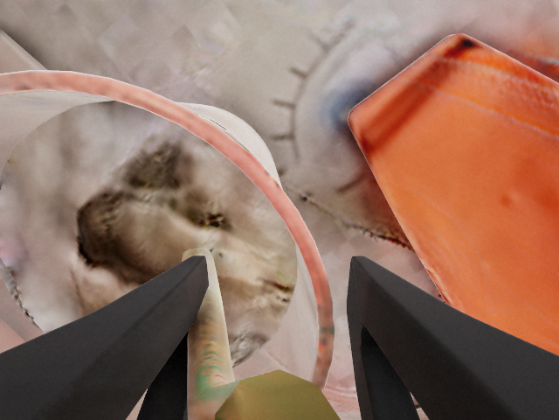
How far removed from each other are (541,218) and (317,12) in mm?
114

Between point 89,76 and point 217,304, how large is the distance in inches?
1.82

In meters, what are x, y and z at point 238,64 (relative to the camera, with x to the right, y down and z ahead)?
(-0.016, -0.057, 0.155)

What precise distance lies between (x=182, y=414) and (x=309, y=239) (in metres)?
0.036

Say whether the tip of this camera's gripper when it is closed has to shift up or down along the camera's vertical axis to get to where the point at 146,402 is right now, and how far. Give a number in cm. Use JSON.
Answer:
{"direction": "down", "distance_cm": 1.7}

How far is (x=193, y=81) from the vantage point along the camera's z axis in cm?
15.8

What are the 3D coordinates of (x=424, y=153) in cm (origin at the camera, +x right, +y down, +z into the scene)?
(5.3, -2.1, 14.6)

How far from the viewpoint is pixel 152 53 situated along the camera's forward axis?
0.155m

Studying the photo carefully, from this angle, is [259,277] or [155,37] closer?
[259,277]

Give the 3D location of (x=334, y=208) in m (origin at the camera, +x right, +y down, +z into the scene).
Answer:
(0.024, -0.001, 0.174)

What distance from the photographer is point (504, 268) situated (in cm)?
15.8

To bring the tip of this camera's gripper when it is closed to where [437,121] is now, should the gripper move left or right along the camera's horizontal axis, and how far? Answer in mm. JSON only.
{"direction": "right", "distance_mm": 56}

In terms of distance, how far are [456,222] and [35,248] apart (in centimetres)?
14.3

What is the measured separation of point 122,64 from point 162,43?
18mm

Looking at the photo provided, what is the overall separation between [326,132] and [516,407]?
14.1 cm

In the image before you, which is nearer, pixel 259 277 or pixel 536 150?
pixel 259 277

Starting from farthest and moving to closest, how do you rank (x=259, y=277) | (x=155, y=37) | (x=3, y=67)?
(x=155, y=37)
(x=3, y=67)
(x=259, y=277)

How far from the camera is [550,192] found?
0.146 metres

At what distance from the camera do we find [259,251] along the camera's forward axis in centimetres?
10.4

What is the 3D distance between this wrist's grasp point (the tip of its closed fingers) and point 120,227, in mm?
46

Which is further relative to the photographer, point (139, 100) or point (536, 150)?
point (536, 150)

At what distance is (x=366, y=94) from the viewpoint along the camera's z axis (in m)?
0.157

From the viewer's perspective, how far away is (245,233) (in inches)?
4.01

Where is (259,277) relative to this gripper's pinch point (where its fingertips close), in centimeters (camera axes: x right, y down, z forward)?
(-0.5, 0.3, 2.1)

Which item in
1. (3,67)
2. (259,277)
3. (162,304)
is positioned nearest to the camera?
(162,304)

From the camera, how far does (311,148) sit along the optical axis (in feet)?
0.541

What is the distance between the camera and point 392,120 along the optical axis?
0.144 meters
